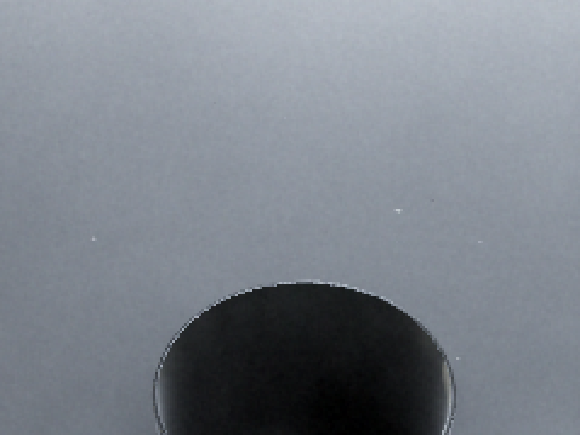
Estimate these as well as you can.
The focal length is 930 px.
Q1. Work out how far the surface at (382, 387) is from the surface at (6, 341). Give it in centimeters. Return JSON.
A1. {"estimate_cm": 11}

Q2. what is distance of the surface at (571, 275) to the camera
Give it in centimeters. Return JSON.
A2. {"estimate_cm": 27}

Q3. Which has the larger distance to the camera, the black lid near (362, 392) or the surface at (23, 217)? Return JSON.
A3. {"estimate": "surface at (23, 217)"}

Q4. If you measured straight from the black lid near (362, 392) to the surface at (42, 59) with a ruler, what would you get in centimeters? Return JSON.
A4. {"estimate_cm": 24}

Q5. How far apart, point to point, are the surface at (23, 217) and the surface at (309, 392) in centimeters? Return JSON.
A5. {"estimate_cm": 13}

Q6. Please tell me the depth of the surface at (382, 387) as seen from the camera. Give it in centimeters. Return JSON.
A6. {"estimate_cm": 20}

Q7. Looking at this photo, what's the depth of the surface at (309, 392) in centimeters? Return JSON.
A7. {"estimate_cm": 21}

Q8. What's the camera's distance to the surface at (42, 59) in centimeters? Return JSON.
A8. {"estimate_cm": 38}

